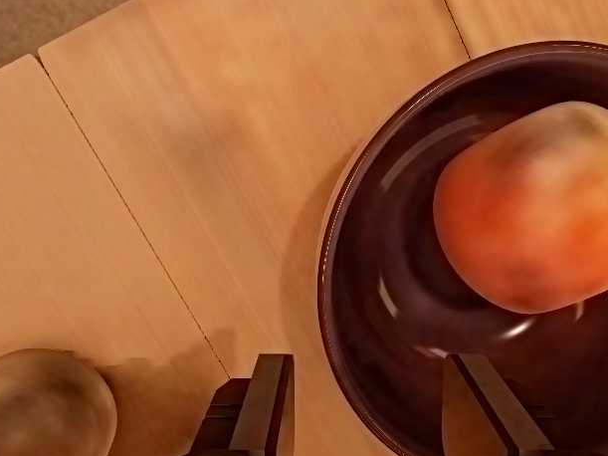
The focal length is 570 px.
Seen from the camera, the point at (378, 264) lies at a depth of 23 centimetres.
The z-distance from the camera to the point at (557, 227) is 16 centimetres.
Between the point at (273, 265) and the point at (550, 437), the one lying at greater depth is the point at (273, 265).
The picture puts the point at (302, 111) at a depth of 23 centimetres.
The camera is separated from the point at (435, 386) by 23 centimetres.
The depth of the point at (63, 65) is 22 centimetres.
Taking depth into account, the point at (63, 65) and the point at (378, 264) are 14 centimetres apart.
